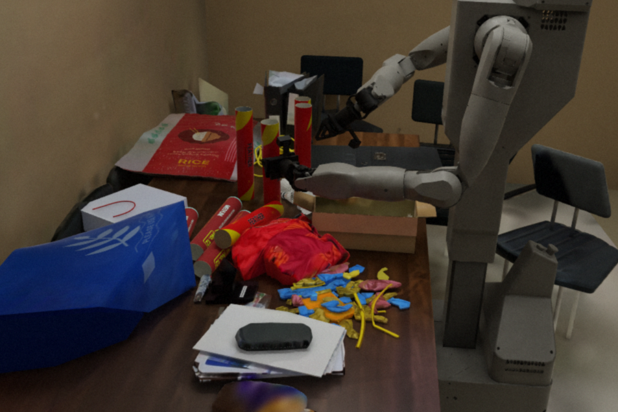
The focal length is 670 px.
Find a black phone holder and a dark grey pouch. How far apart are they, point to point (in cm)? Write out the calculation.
Black phone holder: at (225, 281), depth: about 182.7 cm
Dark grey pouch: at (265, 340), depth: about 155.5 cm
Gap in the image plane: about 17.7 cm
Depth gap = 182.7 - 155.5 = 27.2 cm
Distance = sqrt(gap in the image plane^2 + depth gap^2) = sqrt(17.7^2 + 27.2^2) = 32.5 cm
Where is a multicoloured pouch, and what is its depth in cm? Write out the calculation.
Position in the image: (275, 405)
Edge pixels: (216, 399), (306, 406)
Span in pixels = sqrt((306 - 216)^2 + (406 - 399)^2) = 90 px
Actual span: about 19.6 cm
Distance = focal length * actual span / span in pixels = 670 * 19.6 / 90 = 145.9 cm
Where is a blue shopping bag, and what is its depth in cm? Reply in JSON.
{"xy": [80, 308], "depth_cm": 149.5}
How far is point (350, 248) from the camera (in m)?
2.101
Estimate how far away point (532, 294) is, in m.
2.384
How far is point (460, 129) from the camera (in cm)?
210.1
